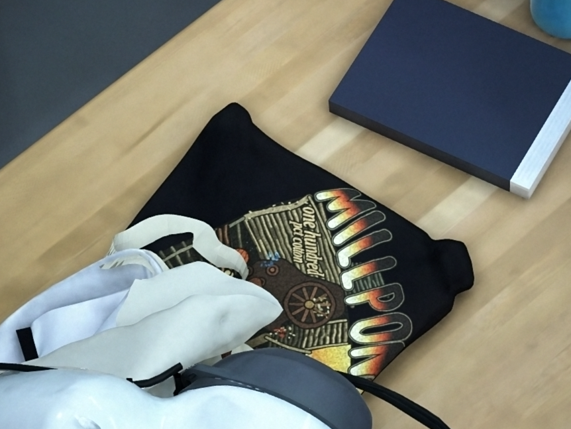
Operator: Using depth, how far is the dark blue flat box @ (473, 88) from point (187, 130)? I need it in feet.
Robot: about 0.9 feet
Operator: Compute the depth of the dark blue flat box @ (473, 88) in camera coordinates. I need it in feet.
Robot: about 8.2 feet
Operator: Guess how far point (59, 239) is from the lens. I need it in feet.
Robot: about 8.1 feet
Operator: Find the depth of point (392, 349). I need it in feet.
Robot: about 7.7 feet
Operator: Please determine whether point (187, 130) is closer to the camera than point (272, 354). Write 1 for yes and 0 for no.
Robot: 0
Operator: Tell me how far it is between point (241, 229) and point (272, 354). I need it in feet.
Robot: about 2.6 feet
